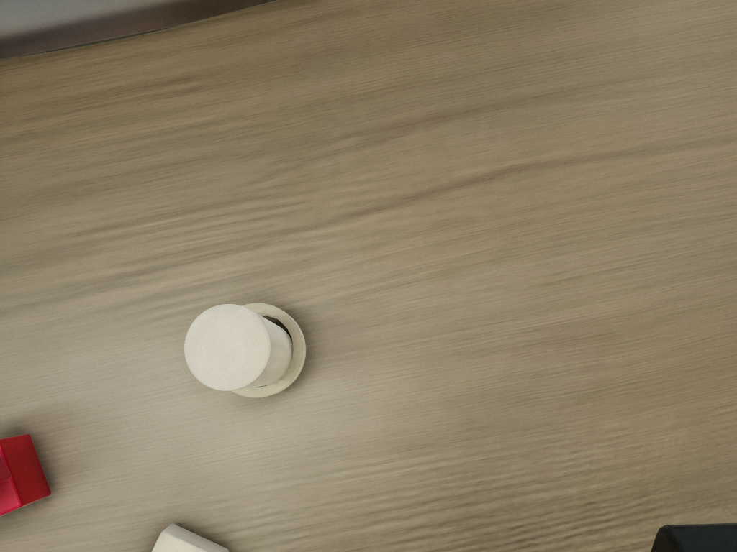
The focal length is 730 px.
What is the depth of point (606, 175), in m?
0.351
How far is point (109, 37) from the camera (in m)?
0.360
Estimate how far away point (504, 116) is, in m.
0.354
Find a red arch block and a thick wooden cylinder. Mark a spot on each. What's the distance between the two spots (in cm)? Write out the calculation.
Red arch block: pixel (20, 464), depth ≈ 31.0 cm
Thick wooden cylinder: pixel (262, 351), depth ≈ 24.5 cm
Difference across the image ≈ 12.6 cm
Depth difference = 31.0 - 24.5 = 6.5 cm
Distance = √(difference across the image² + depth difference²) = √(12.6² + 6.5²) = 14.2 cm
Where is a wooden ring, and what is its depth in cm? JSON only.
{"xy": [260, 392], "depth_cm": 31.9}
